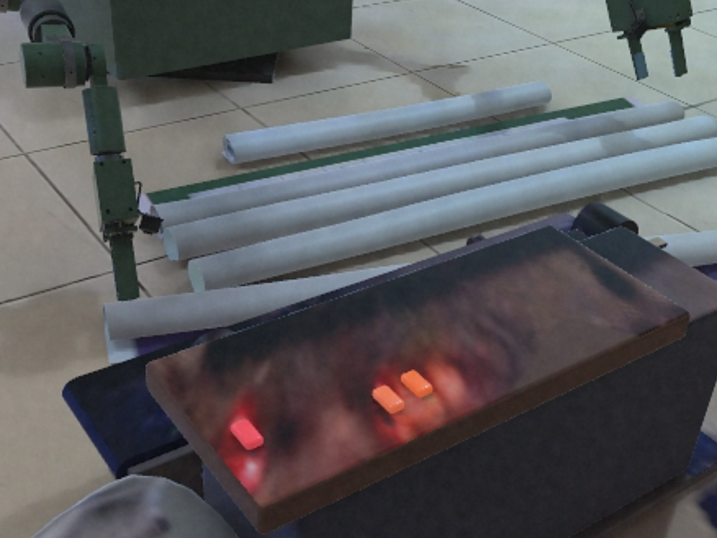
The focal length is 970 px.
Is the spot at (310, 77) at a shallower depth than the white banner roll near (403, 226)? (Y/N)
Answer: N.
What's the distance from my viewpoint to the spot at (616, 530)?
Answer: Around 98.4 cm.
how far away is the spot at (616, 530) from the white banner roll near (403, 226)
Answer: It comes to 57.7 cm.
Kindly provide the distance between the spot at (310, 77) and the spot at (678, 303).
Answer: I get 121.9 cm.
The spot at (63, 327) or the spot at (63, 519): which one is farther away from the camera?
Answer: The spot at (63, 327) lies farther out.
What's the distance to the spot at (709, 530) from the camera position?
Answer: Approximately 99.4 cm.
depth from camera for the spot at (117, 174)
Answer: The camera is 114.3 cm from the spot at (117, 174).
What's the length of the vector from the spot at (709, 530) to the spot at (63, 519)?
Answer: My estimate is 64.6 cm.
